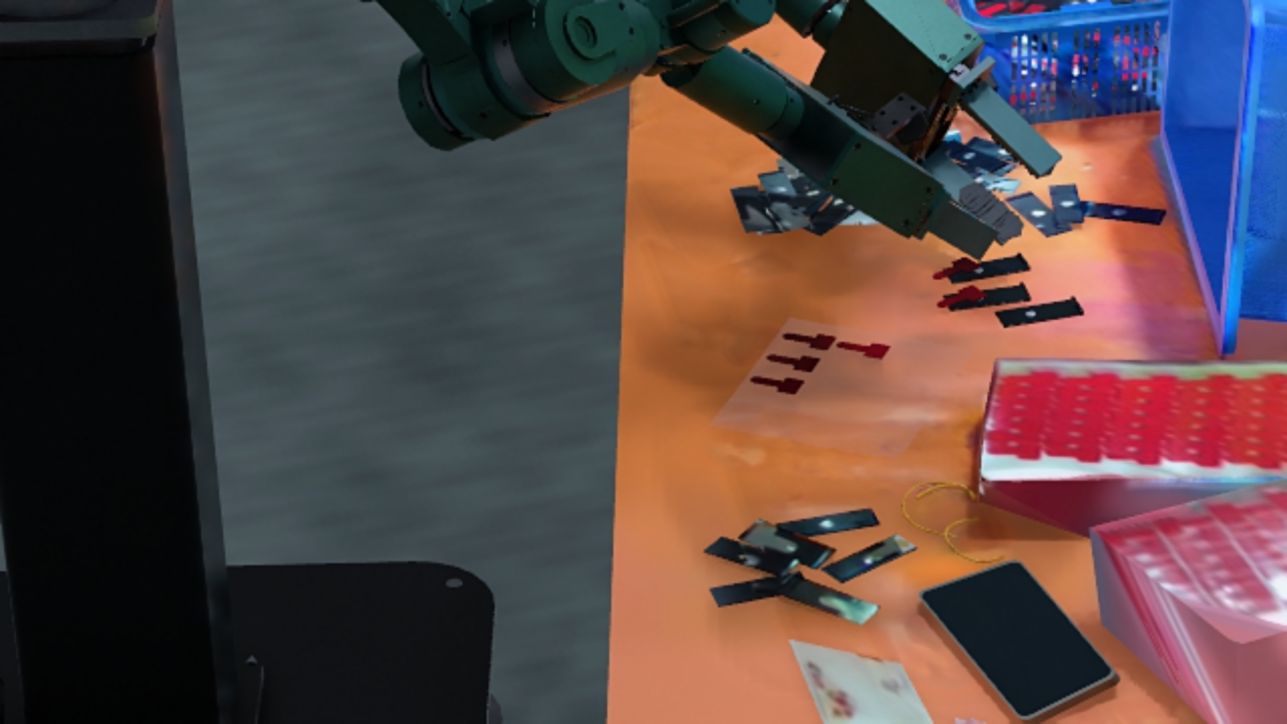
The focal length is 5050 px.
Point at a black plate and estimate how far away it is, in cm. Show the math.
Location: (996, 268)
Edges: (949, 277), (1027, 261)
Apparent size = sqrt((1027 - 949)^2 + (277 - 261)^2) = 80 px
True size ≈ 5.7 cm
Depth = focal length * true size / apparent size = 5050 * 5.7 / 80 = 359.8 cm
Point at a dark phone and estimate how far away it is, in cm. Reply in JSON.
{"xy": [990, 628], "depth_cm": 313.3}
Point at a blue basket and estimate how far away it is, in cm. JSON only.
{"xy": [1076, 13], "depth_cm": 366.0}
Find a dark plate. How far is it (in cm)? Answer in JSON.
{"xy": [743, 202], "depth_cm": 362.6}
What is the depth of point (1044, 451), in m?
3.26
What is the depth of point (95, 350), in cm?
346.0
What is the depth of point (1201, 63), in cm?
365.1
